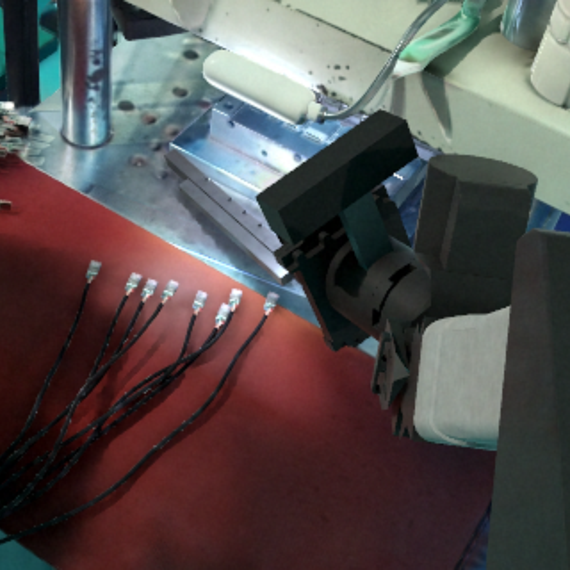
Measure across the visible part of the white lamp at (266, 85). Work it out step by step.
Actual size ≈ 2.7 cm
Opposite edges: (256, 108), (274, 71)
Apparent size = √((274 - 256)² + (108 - 71)²) = 41 px
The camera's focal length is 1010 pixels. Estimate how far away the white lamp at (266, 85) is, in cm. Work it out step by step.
Distance = focal length × actual size / apparent size = 1010 × 2.7 / 41 = 66.5 cm
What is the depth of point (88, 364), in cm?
72.1
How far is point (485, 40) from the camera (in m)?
0.614
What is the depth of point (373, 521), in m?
0.659
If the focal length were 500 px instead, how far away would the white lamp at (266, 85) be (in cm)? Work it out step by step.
Distance = focal length × actual size / apparent size = 500 × 2.7 / 41 = 32.9 cm
